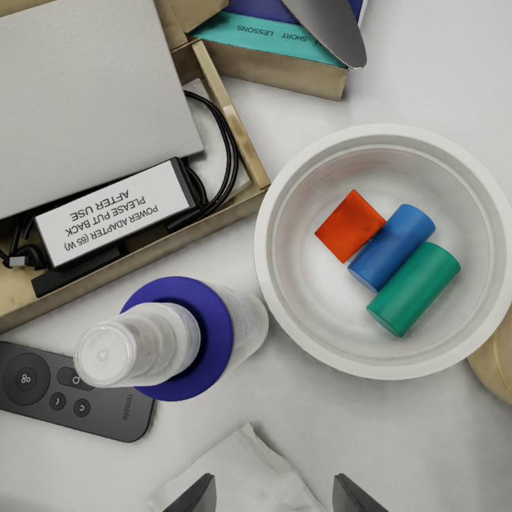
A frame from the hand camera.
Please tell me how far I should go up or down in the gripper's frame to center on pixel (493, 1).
Up by 15.6 cm
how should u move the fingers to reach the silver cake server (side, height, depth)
Right by 2.8 cm; up by 14.7 cm; forward by 24.4 cm
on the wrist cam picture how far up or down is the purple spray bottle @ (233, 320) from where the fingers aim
Up by 1.1 cm
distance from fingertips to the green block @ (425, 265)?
About 17.5 cm
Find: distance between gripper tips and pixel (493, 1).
About 37.7 cm
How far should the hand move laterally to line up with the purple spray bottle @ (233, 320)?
Left by 1.7 cm
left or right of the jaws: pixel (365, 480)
Right
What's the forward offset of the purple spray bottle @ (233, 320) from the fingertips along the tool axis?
About 6.4 cm
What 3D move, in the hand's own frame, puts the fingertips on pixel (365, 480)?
Right by 6.4 cm; down by 15.2 cm; forward by 10.4 cm
